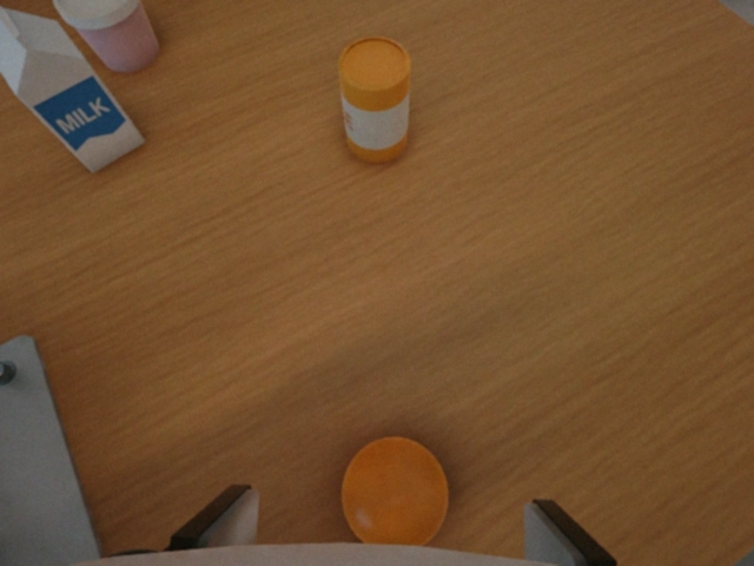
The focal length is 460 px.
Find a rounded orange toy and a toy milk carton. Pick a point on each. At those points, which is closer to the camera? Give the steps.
Rounded orange toy: pixel (387, 507), depth ≈ 19.2 cm
Toy milk carton: pixel (80, 112), depth ≈ 28.4 cm
Depths: 19.2 < 28.4
Answer: rounded orange toy
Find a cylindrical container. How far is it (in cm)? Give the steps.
Pixel: (370, 71)
Opposite edges: (341, 99), (408, 99)
Size in the image = 408 − 341 = 67 px
Physical size ≈ 4.1 cm
Depth = focal length × physical size ÷ size in the image = 460 × 4.1 ÷ 67 = 28.1 cm
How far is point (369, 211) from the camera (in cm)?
30.4
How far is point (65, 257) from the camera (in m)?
0.296
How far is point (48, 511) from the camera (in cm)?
23.5
